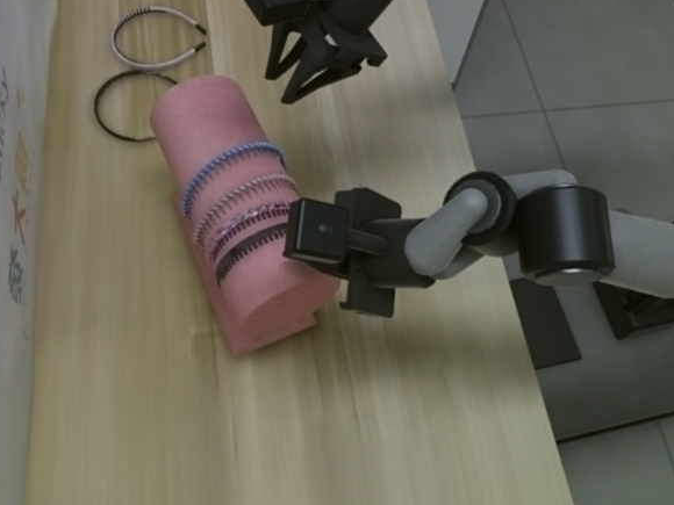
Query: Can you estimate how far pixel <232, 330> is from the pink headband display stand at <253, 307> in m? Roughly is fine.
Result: 0.2 metres
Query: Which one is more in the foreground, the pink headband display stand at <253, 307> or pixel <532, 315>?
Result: The pink headband display stand at <253, 307>
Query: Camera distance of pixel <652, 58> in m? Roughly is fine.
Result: 2.0 metres
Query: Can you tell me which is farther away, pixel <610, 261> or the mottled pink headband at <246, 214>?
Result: The mottled pink headband at <246, 214>
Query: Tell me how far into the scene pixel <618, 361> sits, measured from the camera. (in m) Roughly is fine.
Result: 1.4 metres
